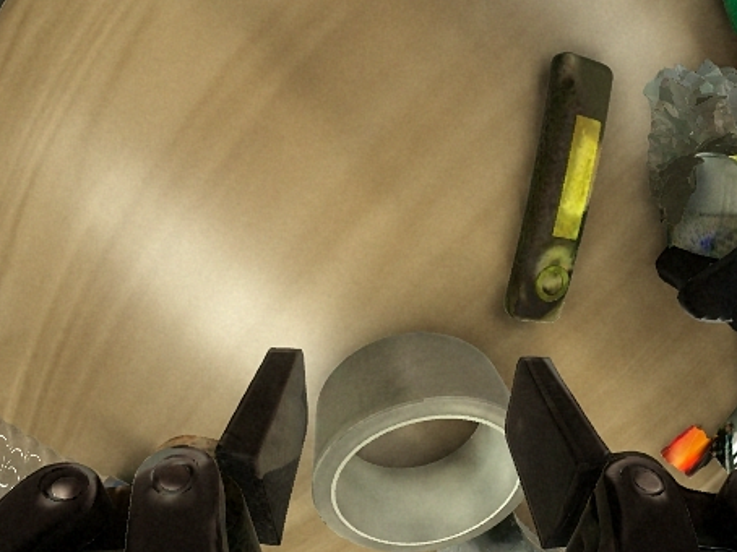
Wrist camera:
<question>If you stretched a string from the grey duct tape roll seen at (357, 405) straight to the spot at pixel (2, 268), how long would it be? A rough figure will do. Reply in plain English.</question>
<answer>My estimate is 18 cm.</answer>
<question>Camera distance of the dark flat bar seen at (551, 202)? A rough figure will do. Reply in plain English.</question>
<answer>15 cm.</answer>
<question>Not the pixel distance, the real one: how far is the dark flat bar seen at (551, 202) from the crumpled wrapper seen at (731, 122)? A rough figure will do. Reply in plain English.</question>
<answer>Around 9 cm, point to point.</answer>
